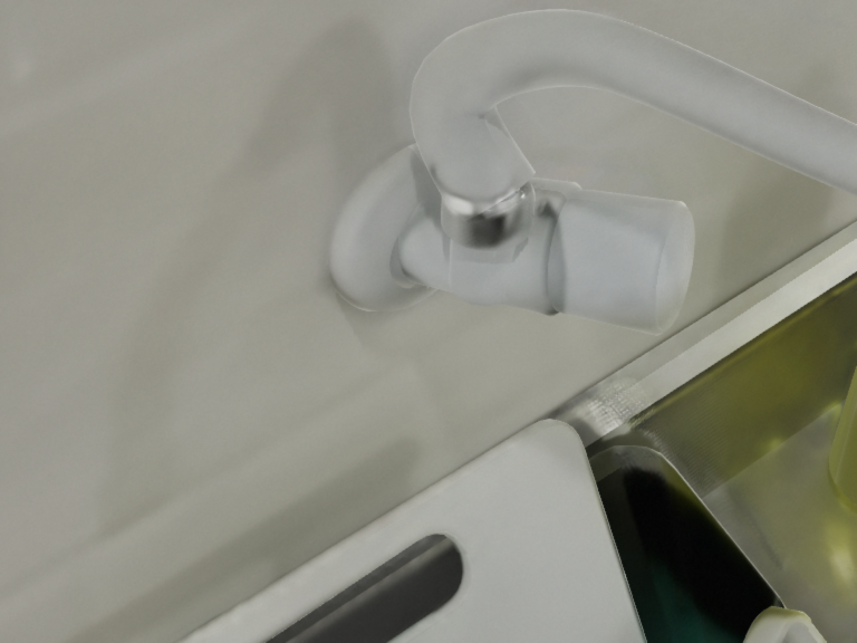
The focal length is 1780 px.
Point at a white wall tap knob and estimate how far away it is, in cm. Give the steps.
Pixel: (623, 260)
Edges: (608, 323), (633, 195)
Size in the image = √((633 - 608)² + (323 - 195)²) = 130 px
Actual size ≈ 3.8 cm
Distance from the camera = focal length × actual size / size in the image = 1780 × 3.8 / 130 = 52.0 cm
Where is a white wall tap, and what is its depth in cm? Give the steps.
Pixel: (474, 260)
Edges: (340, 217), (548, 255)
Size in the image = √((548 - 340)² + (255 - 217)²) = 211 px
Actual size ≈ 6.4 cm
Distance from the camera = focal length × actual size / size in the image = 1780 × 6.4 / 211 = 54.0 cm
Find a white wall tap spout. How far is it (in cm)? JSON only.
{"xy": [455, 126], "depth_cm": 49.3}
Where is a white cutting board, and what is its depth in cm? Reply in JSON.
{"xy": [519, 498], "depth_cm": 62.4}
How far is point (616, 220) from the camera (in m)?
0.51
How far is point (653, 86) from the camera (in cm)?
44.4
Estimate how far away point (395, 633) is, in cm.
67.1
